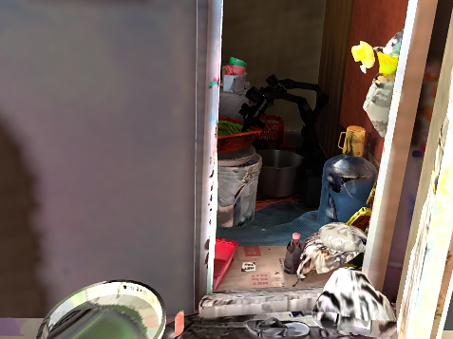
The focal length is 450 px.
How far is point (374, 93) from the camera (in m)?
1.61
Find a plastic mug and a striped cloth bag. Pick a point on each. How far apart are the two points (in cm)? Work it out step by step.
Plastic mug: at (353, 135), depth ≈ 216.6 cm
Striped cloth bag: at (338, 307), depth ≈ 150.8 cm
Gap across the image ≈ 64.8 cm
Depth gap = 216.6 - 150.8 = 65.8 cm
Distance = √(gap across the image² + depth gap²) = √(64.8² + 65.8²) = 92.4 cm
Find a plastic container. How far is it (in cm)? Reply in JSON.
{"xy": [230, 85], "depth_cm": 240.9}
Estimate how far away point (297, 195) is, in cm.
275.5
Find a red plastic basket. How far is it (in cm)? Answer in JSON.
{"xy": [243, 142], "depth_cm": 224.4}
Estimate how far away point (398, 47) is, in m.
1.54
